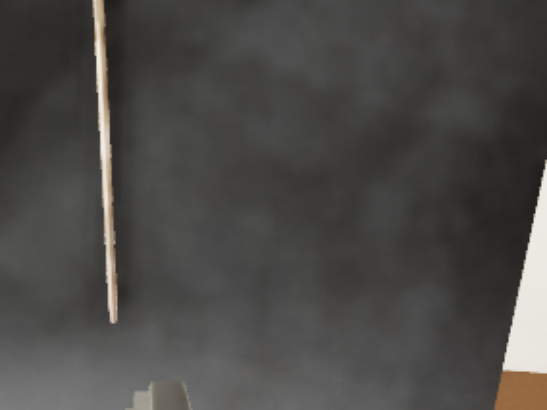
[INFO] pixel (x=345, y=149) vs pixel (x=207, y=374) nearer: pixel (x=345, y=149)
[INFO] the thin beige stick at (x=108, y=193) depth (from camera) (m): 0.257
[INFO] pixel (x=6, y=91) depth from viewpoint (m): 0.240
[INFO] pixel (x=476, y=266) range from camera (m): 0.296
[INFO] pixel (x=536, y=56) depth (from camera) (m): 0.256
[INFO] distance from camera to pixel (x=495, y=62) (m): 0.255
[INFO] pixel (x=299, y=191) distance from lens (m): 0.271
